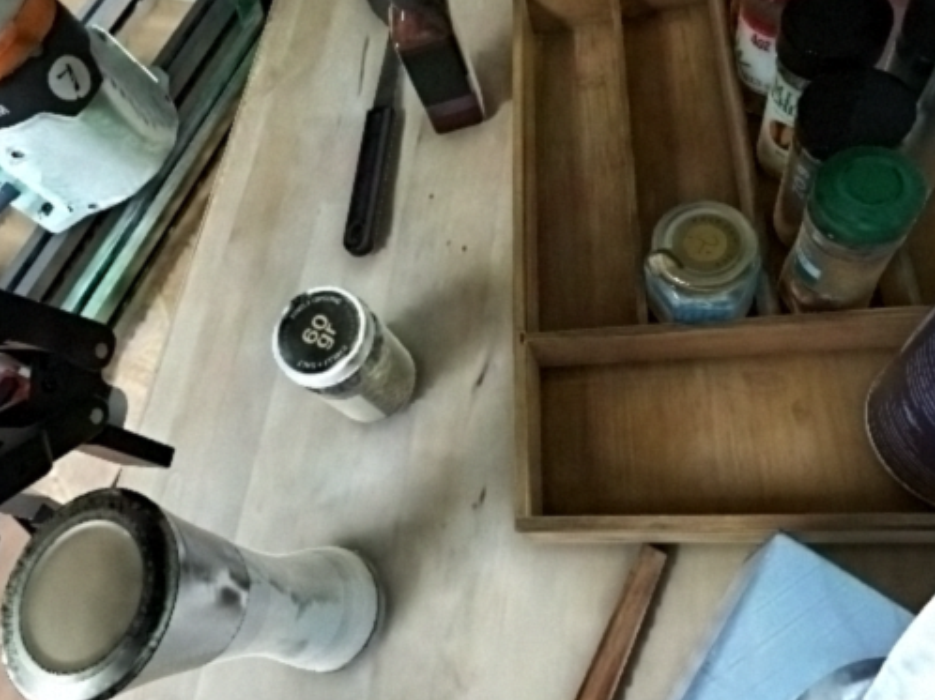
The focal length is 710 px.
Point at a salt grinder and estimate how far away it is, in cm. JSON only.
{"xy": [201, 599], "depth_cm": 23.6}
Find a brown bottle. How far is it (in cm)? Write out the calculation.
Pixel: (419, 8)
Endpoints: (401, 61), (463, 39)
Size in pixels = √((463 − 401)² + (61 − 39)²) = 66 px
True size ≈ 4.2 cm
Distance = focal length × true size ÷ size in pixels = 710 × 4.2 ÷ 66 = 45.2 cm
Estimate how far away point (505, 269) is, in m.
0.453
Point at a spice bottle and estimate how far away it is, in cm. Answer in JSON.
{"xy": [823, 286], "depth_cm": 33.4}
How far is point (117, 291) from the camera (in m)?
0.607
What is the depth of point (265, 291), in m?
0.493
